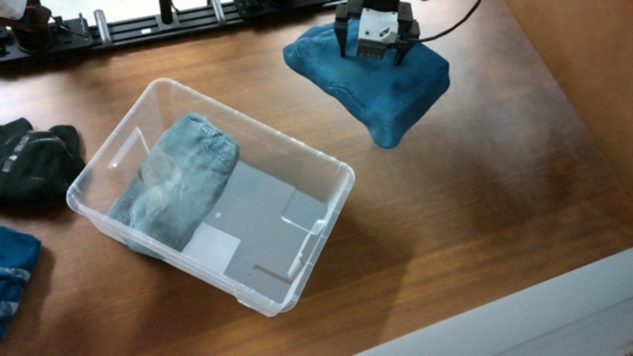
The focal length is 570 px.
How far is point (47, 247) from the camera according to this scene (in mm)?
962

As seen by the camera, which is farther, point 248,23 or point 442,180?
point 248,23

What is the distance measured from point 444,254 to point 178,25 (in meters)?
0.701

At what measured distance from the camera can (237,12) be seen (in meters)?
1.233

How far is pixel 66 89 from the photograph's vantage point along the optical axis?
1101 mm

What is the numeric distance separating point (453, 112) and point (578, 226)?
34.1 cm

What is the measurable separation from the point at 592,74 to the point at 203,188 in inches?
33.01

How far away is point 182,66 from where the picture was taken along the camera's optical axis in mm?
1166

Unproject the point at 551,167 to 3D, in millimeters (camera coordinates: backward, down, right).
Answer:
(-1200, -21, 492)

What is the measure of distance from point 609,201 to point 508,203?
22.7cm

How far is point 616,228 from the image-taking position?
45.62 inches

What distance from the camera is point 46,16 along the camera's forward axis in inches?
39.67

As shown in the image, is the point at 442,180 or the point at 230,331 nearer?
the point at 230,331

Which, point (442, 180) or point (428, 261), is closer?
point (428, 261)

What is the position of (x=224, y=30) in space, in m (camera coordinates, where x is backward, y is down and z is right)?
(-1.219, -0.313, -0.196)

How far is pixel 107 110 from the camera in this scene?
1.095m

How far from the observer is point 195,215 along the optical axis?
3.218 feet
